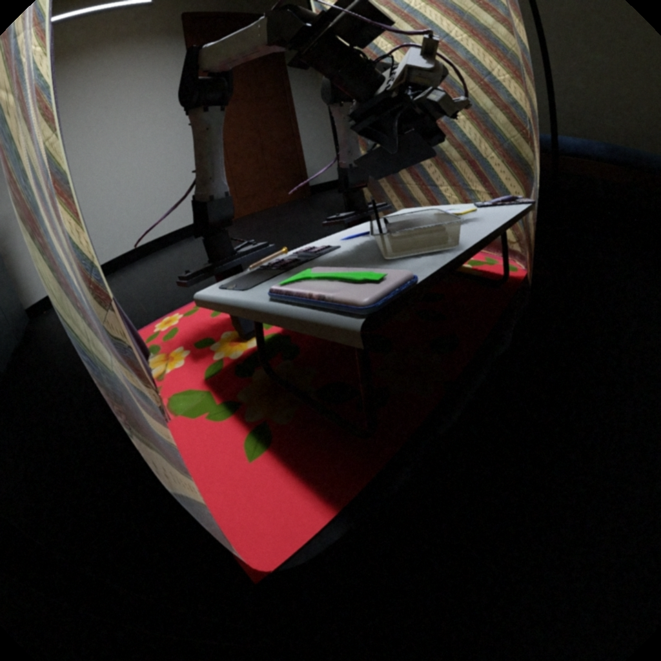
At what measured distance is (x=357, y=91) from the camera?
318 mm

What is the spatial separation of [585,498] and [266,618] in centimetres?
41.5

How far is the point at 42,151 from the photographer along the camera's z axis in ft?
0.714

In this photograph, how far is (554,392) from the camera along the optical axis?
0.416 meters

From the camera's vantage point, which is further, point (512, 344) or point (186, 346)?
point (186, 346)

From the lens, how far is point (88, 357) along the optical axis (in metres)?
0.153

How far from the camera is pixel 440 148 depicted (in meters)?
0.867

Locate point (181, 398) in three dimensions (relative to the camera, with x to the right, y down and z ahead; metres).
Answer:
(-0.305, 0.139, 0.561)

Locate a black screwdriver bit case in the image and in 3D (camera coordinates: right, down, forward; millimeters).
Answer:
(234, 285), at (-145, -68, 443)

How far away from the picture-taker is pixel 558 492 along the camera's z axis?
279mm

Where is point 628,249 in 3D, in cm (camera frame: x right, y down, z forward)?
(132.5, -36.0, 86.0)

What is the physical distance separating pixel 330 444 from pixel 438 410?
6.97 inches

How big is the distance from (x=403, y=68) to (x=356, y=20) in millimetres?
84

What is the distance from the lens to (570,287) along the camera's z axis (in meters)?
0.682

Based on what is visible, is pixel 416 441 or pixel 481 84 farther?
pixel 481 84

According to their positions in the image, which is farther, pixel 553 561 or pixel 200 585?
pixel 200 585

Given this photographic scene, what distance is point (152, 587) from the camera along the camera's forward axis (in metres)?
0.247

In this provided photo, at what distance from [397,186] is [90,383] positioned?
1.262 m
